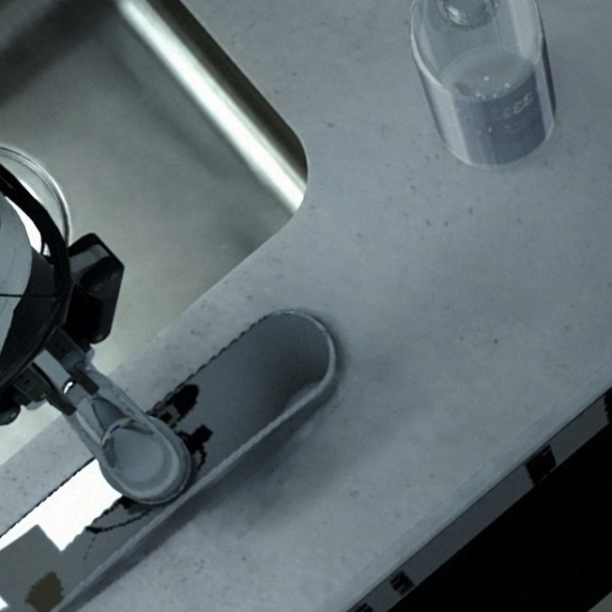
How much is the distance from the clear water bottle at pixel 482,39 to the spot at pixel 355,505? ~0.35 m
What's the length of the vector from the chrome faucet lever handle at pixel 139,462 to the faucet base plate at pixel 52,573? ~0.13 m
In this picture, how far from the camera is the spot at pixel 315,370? ~2.08 m
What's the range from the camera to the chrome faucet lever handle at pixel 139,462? ~1.98 m
